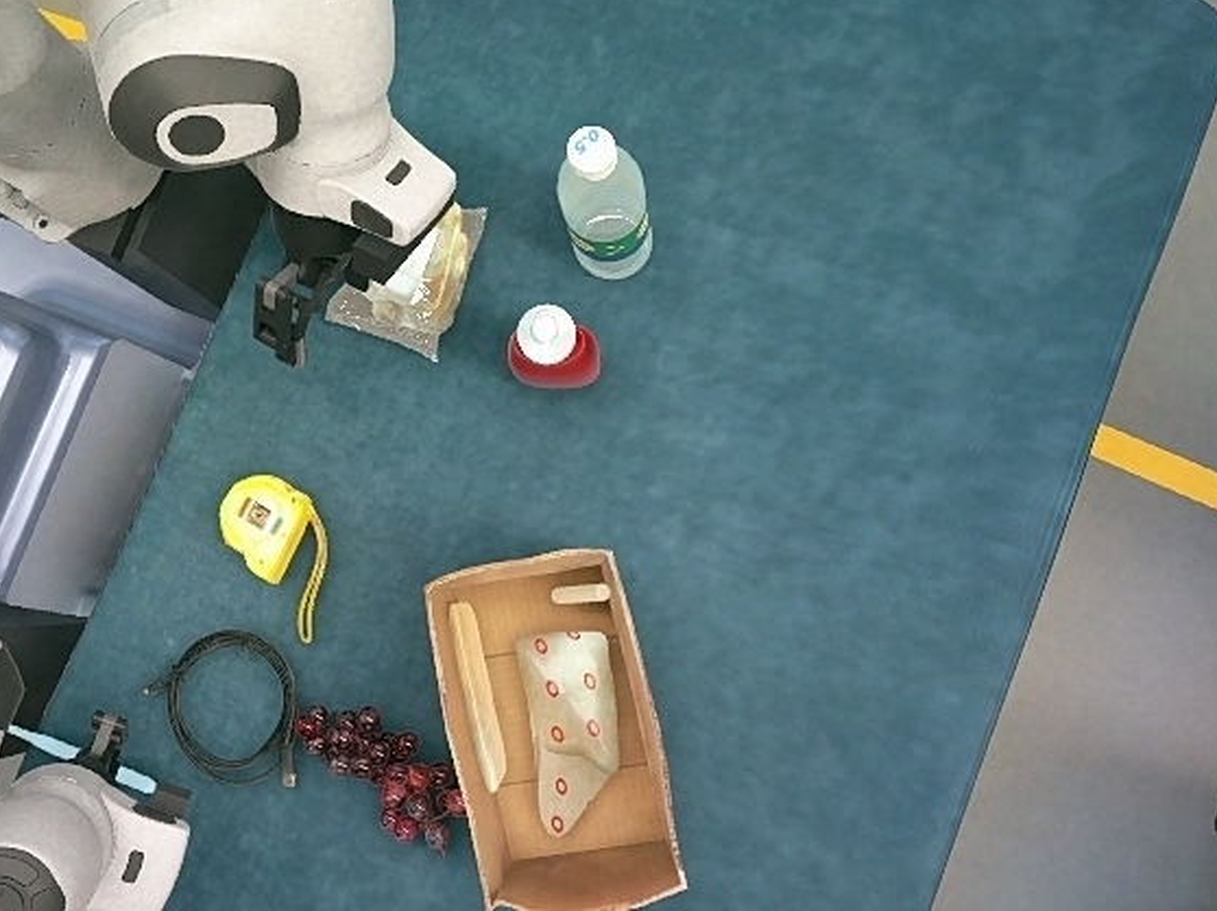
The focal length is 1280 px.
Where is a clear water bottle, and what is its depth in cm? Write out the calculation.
Pixel: (609, 253)
Edge pixels: (566, 224), (647, 206)
Apparent span = sqrt((647 - 566)^2 + (224 - 206)^2) = 83 px
Actual span: about 6.2 cm
Distance = focal length * actual span / apparent span = 1280 * 6.2 / 83 = 95.6 cm
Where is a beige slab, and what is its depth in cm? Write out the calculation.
Pixel: (496, 757)
Edge pixels: (458, 604), (497, 786)
Apparent span = sqrt((497 - 458)^2 + (786 - 604)^2) = 186 px
Actual span: about 13.6 cm
Distance = focal length * actual span / apparent span = 1280 * 13.6 / 186 = 93.6 cm
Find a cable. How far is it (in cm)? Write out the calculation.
Pixel: (260, 646)
Edge pixels: (193, 645), (289, 786)
Apparent span = sqrt((289 - 193)^2 + (786 - 645)^2) = 171 px
Actual span: about 14.1 cm
Distance = focal length * actual span / apparent span = 1280 * 14.1 / 171 = 105.5 cm
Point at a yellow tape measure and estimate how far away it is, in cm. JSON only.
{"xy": [275, 528], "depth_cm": 105.6}
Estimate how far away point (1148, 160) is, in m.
1.042
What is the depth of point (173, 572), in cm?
109.8
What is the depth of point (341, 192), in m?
0.814
